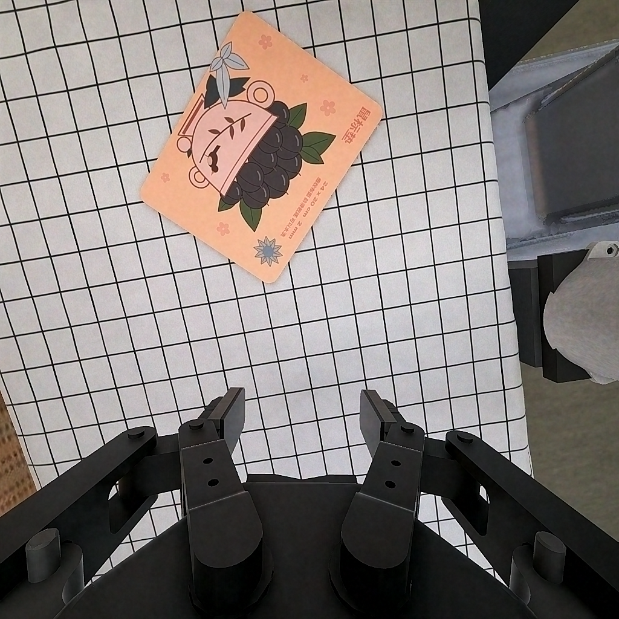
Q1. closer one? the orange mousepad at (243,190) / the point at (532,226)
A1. The orange mousepad at (243,190).

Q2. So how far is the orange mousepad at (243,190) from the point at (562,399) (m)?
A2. About 1.516 metres.

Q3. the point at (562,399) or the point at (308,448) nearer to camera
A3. The point at (308,448).

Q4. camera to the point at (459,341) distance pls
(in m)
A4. About 0.386 metres.

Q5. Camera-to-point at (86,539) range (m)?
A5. About 0.070 metres.

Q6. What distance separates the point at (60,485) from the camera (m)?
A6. About 0.071 metres.

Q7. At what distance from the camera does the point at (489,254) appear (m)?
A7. About 0.372 metres.

